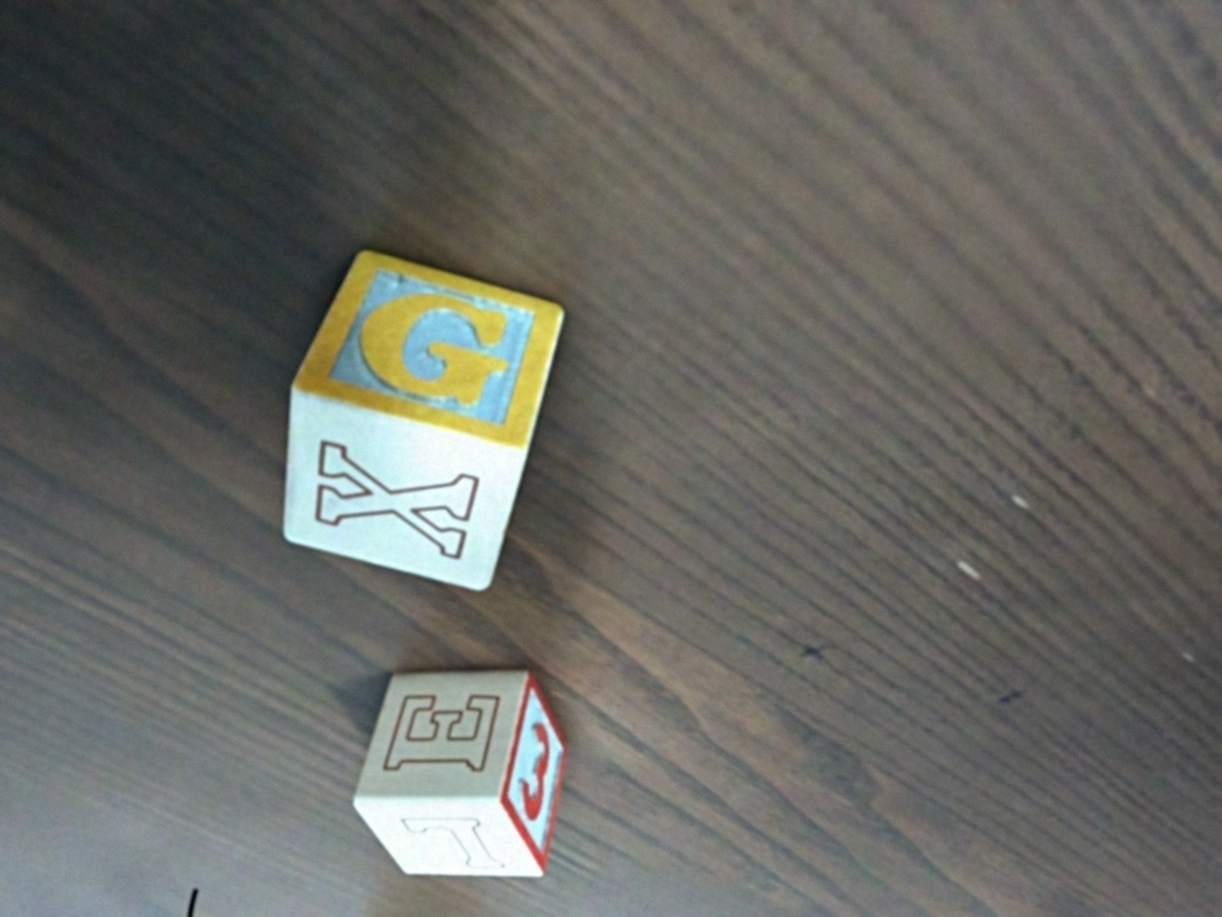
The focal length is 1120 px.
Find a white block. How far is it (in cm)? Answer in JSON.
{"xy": [431, 488], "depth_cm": 14.4}
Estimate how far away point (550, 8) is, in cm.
12.8
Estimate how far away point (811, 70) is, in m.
0.129
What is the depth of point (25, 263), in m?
0.165
